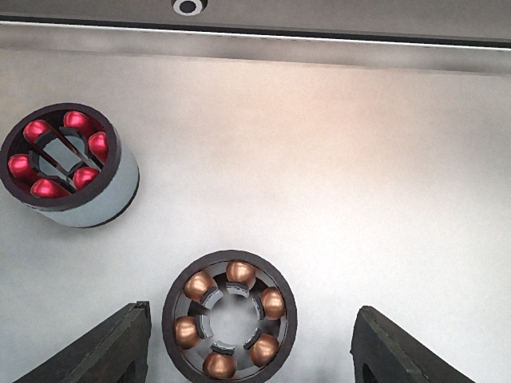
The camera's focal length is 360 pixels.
Relative to the end effector, the black rimmed cylinder at (198, 272) falls on the left.
Laterally, the spot at (11, 343) lies away from the gripper tips by 3in left.
The lateral and vertical move bringing the gripper in line with the spot at (179, 56) is 1in left and 2in up.
The fingertips would draw level with the spot at (179, 56) after a forward move of 4in.
